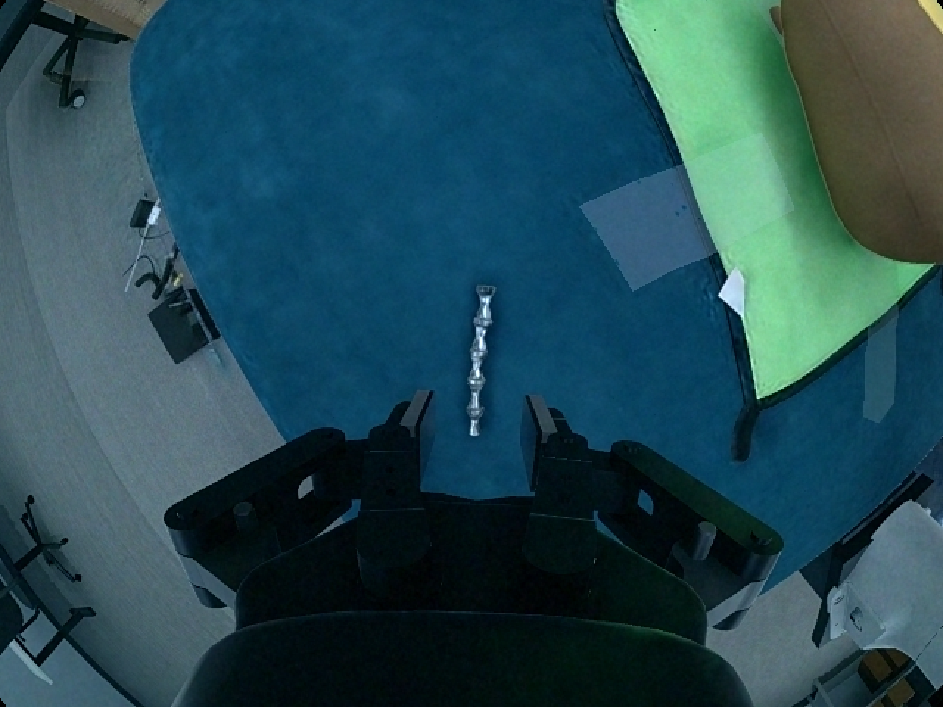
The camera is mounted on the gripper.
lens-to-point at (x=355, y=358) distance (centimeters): 22.4
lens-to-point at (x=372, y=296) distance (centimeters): 21.5
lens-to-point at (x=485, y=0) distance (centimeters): 16.9
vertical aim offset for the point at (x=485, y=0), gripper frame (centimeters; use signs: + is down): -21.9
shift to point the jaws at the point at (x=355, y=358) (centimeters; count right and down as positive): (-7.1, -0.6)
